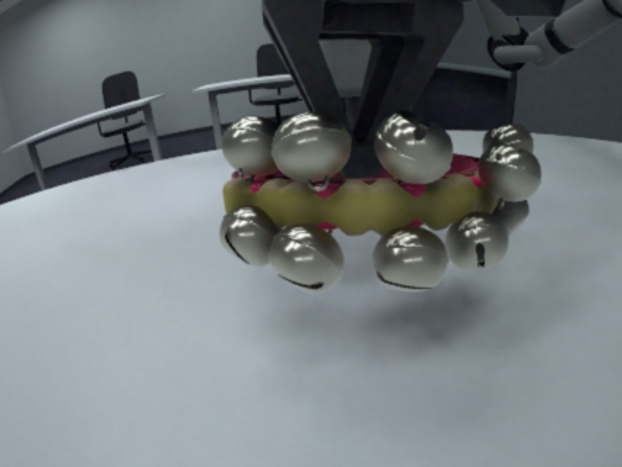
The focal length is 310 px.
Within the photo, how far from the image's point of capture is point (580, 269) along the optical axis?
132 mm

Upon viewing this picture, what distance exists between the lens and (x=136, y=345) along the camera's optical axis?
112mm

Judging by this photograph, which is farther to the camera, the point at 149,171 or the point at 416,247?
the point at 149,171

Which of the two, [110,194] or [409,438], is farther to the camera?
[110,194]

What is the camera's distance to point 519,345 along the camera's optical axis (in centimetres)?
10.0

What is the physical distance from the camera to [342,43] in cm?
45.0

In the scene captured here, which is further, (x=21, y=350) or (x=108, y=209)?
(x=108, y=209)

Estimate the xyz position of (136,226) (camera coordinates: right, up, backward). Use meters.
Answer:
(-0.129, 0.005, -0.204)

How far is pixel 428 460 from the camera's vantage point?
2.72 inches

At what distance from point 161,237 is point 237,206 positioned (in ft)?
0.422

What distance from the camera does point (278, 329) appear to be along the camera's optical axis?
12.0 cm

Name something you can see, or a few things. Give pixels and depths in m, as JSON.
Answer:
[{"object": "handbell", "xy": [267, 197], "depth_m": 0.081}]

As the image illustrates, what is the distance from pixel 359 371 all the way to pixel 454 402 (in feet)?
0.117

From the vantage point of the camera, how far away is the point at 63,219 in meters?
0.231

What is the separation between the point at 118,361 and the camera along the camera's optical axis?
0.340ft

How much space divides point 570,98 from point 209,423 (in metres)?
1.960

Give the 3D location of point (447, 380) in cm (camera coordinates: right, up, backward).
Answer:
(4.8, -5.1, -9.3)

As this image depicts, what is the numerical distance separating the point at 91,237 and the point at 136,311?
0.114m
